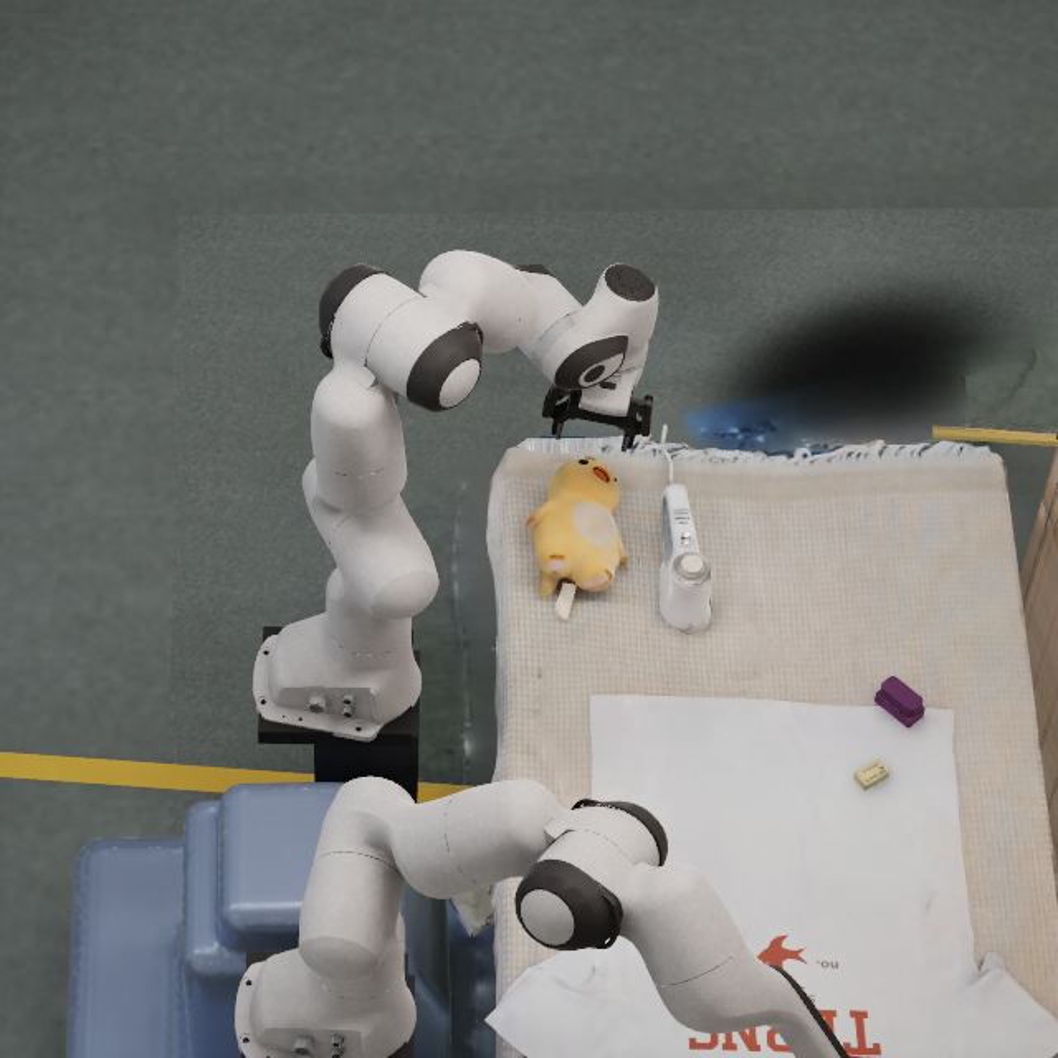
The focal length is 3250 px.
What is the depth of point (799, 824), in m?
4.259
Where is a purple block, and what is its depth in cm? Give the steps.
Position in the image: (913, 710)
Edges: (881, 685), (920, 717)
Size in pixels = √((920 − 881)² + (717 − 685)²) = 50 px
Actual size ≈ 6.8 cm
Depth = focal length × actual size / size in pixels = 3250 × 6.8 / 50 = 442.0 cm
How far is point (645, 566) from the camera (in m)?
4.506
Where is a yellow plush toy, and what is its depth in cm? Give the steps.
Position in the image: (581, 503)
Edges: (534, 545), (618, 529)
Size in pixels = √((618 − 534)² + (545 − 529)²) = 86 px
Actual size ≈ 11.9 cm
Depth = focal length × actual size / size in pixels = 3250 × 11.9 / 86 = 449.7 cm
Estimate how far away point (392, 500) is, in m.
3.963
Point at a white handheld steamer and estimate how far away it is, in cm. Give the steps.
Position in the image: (685, 599)
Edges: (686, 488), (686, 633)
Size in pixels = 633 − 488 = 145 px
Actual size ≈ 20.4 cm
Depth = focal length × actual size / size in pixels = 3250 × 20.4 / 145 = 457.2 cm
